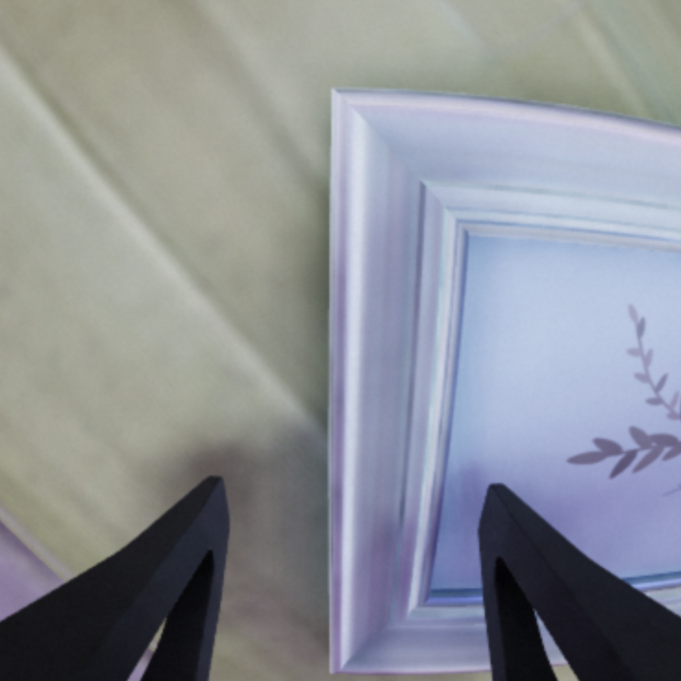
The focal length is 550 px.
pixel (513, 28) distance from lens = 10 centimeters
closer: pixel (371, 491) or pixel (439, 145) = pixel (439, 145)
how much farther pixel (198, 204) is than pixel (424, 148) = 2 centimeters
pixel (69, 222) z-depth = 12 centimeters
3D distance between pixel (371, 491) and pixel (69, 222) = 9 centimeters
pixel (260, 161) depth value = 11 centimeters
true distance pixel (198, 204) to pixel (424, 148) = 5 centimeters
